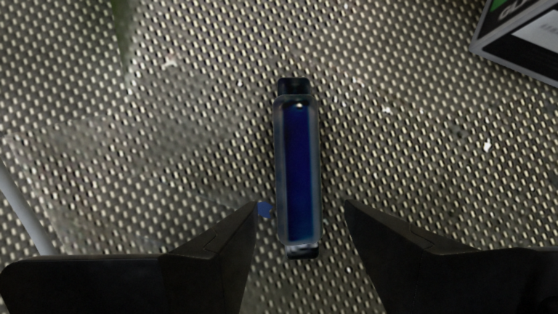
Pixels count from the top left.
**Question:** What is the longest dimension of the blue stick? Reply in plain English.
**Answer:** It measures roughly 11.1 cm.

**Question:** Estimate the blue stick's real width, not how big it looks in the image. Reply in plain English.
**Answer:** My estimate is 2.8 cm.

